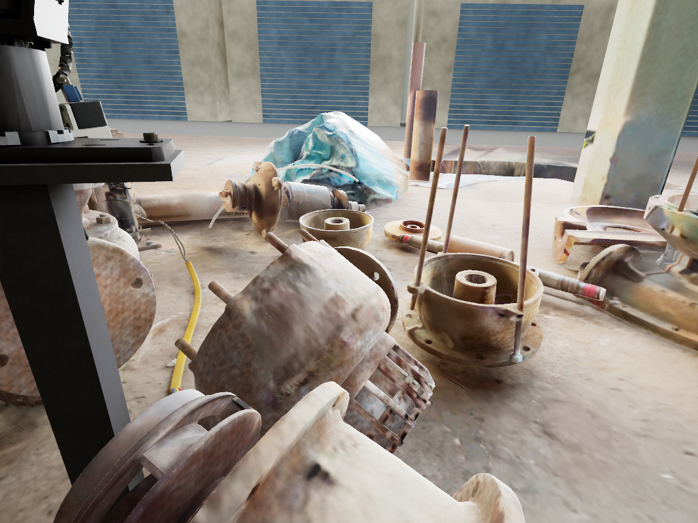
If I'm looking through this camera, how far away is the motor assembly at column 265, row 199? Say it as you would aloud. One hundred twenty-three centimetres.
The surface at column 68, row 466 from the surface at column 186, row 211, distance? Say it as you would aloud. One hundred nineteen centimetres.
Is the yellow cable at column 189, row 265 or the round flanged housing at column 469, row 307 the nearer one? The round flanged housing.
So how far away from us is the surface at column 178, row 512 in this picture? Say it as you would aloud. Twenty-three centimetres.
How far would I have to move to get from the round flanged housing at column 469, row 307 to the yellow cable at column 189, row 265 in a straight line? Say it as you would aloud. Seventy-four centimetres.
